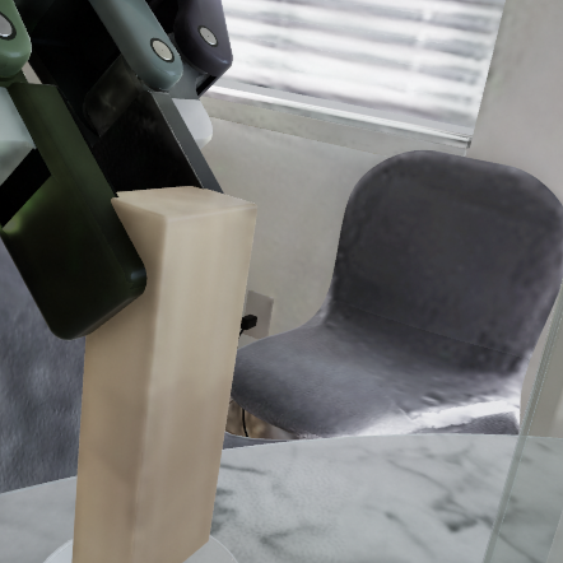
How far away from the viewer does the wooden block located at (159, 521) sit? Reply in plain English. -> About 12.0 cm.
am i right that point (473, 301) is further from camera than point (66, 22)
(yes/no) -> Yes.
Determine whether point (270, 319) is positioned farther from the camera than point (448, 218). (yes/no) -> Yes.
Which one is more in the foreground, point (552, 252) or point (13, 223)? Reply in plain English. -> The closer one is point (13, 223).
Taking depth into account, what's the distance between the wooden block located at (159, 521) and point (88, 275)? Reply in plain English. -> Roughly 5.0 cm.
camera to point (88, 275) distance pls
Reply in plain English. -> I'd say 10.0 cm.
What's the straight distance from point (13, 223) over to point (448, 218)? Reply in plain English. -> Somewhere around 112.2 cm.
